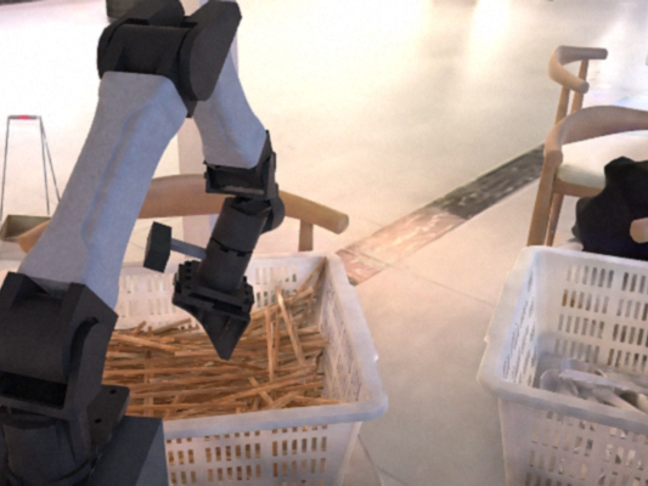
Operator: How far away does the wooden chair at (640, 233) sit from the point where this was shot, in centimeters? Number only.
Robot: 116.8
Operator: Looking at this photo, is point (637, 253) or point (530, 342) farther from where the picture was taken?
Robot: point (637, 253)
Operator: farther from camera: point (118, 45) than point (644, 359)? True or false?
Robot: false
Operator: How much is the distance from point (644, 359) to the wooden chair at (640, 233), in centimeters? Number only.
Robot: 24.7
Operator: Which one's nearer, point (306, 321) or point (367, 376)?
Robot: point (367, 376)
